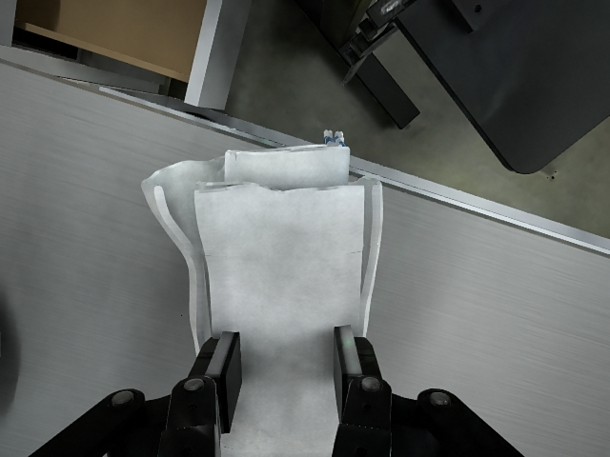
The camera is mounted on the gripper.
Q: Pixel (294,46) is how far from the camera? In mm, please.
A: roughly 1176 mm
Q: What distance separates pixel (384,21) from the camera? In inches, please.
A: roughly 12.2 in
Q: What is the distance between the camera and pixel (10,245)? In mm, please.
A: roughly 362 mm
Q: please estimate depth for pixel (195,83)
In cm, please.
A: roughly 55.3 cm
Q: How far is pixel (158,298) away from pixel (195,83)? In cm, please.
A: roughly 31.6 cm
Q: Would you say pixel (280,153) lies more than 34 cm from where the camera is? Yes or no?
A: no
